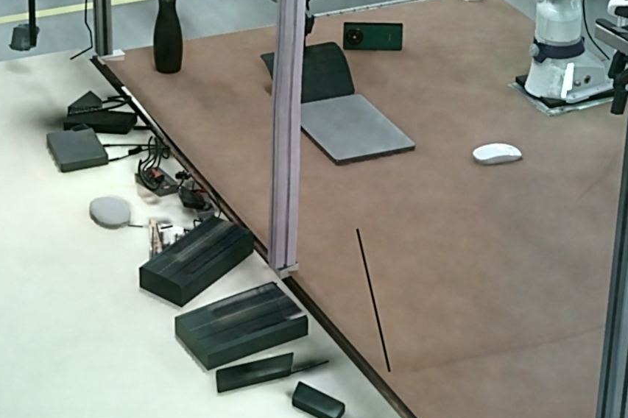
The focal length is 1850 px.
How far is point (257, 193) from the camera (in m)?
4.192
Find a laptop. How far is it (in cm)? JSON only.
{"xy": [358, 130], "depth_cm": 444.0}
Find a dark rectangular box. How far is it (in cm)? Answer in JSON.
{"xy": [242, 377], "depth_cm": 351.2}
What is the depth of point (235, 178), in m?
4.252
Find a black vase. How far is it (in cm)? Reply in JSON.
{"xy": [167, 64], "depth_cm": 472.4}
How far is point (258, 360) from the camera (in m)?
3.560
